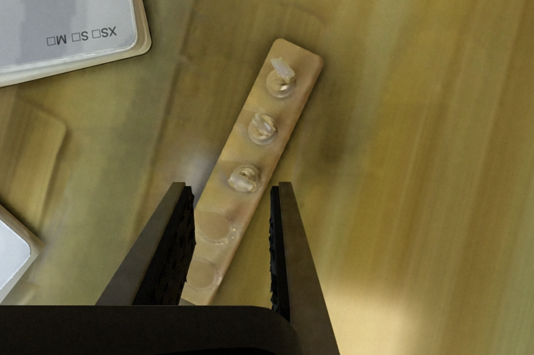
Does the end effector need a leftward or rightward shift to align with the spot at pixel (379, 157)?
right

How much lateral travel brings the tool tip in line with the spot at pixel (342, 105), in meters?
right by 0.044

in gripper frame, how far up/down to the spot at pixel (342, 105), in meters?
up by 0.024

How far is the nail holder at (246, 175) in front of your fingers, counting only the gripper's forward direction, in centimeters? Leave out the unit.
2.2

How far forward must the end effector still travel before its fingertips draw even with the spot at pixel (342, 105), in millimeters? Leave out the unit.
50

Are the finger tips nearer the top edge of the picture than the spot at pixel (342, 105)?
no

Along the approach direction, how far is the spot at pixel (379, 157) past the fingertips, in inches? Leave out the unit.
1.6

